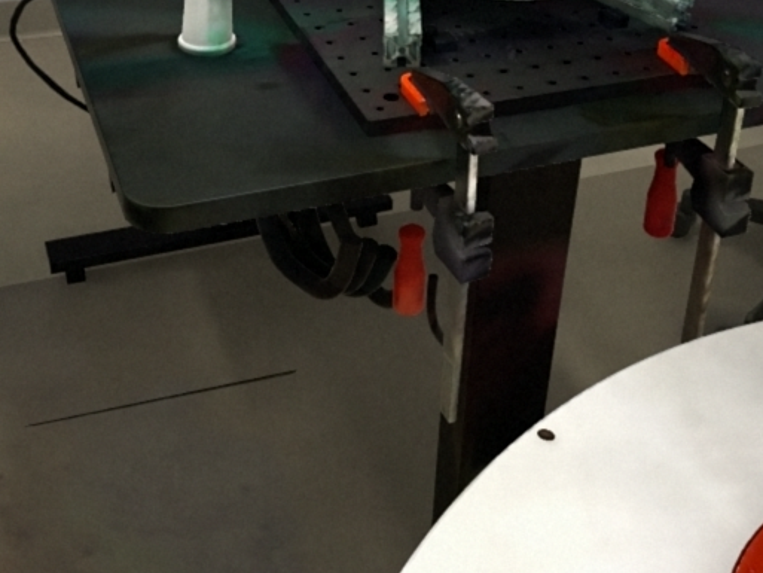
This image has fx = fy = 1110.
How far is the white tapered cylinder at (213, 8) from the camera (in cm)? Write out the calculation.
Real size ≈ 3.3 cm
Edge pixels: (184, 11), (231, 7)
Apparent size = √((231 - 184)² + (11 - 7)²) = 47 px
Distance from the camera = focal length · real size / apparent size = 1110 · 3.3 / 47 = 77.9 cm
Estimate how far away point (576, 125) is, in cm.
73.6
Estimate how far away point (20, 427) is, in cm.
160.4
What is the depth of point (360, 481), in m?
1.56
